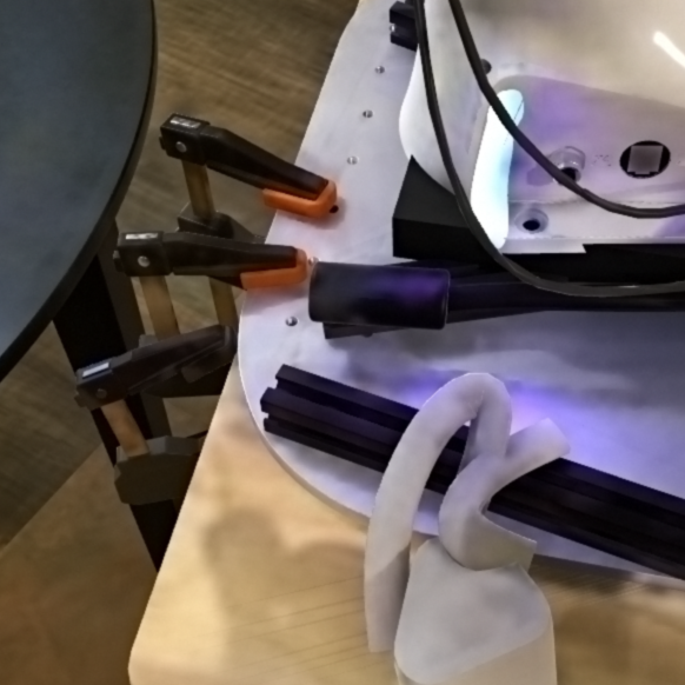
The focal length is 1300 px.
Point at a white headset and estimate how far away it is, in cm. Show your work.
Location: (454, 651)
Edges: (364, 564), (527, 572)
Size in pixels = √((527 − 364)² + (572 − 564)²) = 163 px
Actual size ≈ 6.9 cm
Distance from the camera = focal length × actual size ÷ size in pixels = 1300 × 6.9 ÷ 163 = 55.0 cm
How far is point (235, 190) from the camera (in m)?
1.958
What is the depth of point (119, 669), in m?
1.539
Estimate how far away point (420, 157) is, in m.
0.676
